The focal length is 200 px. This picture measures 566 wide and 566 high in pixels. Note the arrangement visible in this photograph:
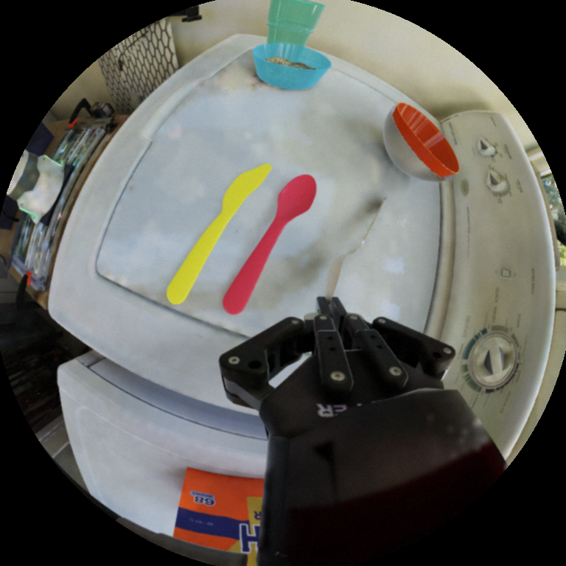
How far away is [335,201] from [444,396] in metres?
0.21

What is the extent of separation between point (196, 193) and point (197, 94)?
0.607 feet

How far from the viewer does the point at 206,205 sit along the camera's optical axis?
0.586ft

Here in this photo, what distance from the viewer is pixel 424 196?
0.24m

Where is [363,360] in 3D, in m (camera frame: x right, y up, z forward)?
(0.039, -0.037, 0.086)

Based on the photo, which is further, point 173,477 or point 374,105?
point 374,105

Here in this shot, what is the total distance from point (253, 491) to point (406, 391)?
0.26m

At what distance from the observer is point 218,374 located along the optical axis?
0.596 feet

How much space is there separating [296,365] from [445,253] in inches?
11.07

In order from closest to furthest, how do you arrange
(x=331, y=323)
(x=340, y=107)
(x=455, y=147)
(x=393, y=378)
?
1. (x=393, y=378)
2. (x=331, y=323)
3. (x=340, y=107)
4. (x=455, y=147)

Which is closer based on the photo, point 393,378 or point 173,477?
point 393,378

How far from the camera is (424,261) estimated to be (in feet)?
0.76

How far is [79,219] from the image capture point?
15.0 centimetres

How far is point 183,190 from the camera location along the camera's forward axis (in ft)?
0.57

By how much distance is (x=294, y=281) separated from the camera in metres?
0.19

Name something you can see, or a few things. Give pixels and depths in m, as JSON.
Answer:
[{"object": "large washer dial", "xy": [486, 351], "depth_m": 0.146}, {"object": "orange bowl", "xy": [441, 158], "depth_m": 0.191}, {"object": "blue bowl", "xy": [267, 75], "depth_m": 0.172}]

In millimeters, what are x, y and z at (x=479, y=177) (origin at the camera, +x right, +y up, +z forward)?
(351, 189, 197)

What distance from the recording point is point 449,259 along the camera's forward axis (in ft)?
0.79
